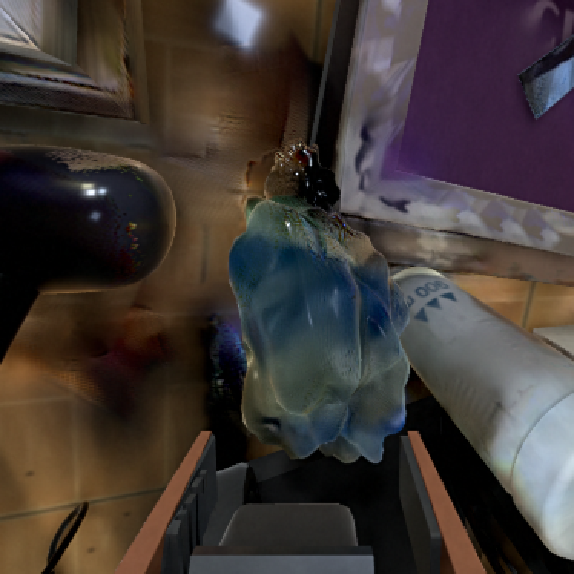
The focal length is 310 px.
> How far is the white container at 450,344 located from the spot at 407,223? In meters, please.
Roughly 0.100 m.
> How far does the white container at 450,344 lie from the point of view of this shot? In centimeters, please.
Roughly 23.1 cm from the viewpoint.
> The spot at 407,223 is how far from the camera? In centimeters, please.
Close to 25.2 cm.
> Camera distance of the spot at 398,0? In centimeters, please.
About 17.0 cm.
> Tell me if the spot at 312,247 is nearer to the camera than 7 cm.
No.
